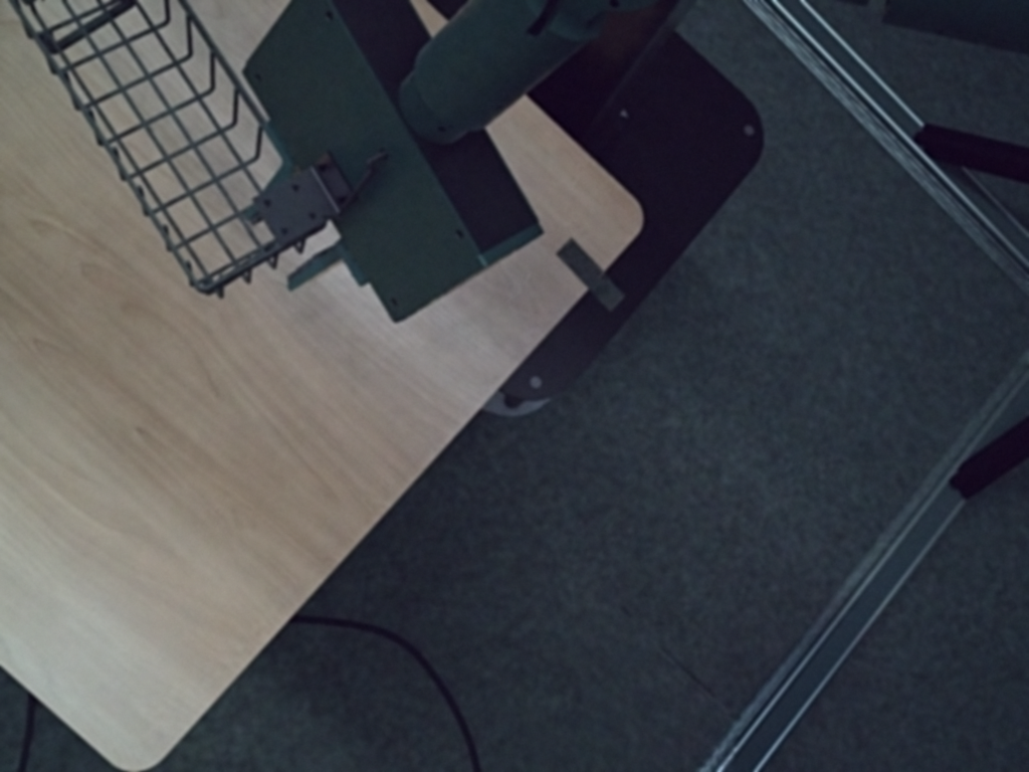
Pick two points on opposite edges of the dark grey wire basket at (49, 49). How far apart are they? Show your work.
Real span ~ 9.1 cm
Edge pixels: (110, 156), (235, 74)
Apparent span = sqrt((235 - 110)**2 + (156 - 74)**2) = 149 px
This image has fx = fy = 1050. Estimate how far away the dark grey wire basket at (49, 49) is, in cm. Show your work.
Depth = focal length * real span / apparent span = 1050 * 9.1 / 149 = 64.1 cm
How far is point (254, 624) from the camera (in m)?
0.763
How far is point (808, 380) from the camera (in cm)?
162.4
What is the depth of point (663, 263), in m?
1.178
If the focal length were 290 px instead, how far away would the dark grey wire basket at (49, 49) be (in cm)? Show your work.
Depth = focal length * real span / apparent span = 290 * 9.1 / 149 = 17.7 cm
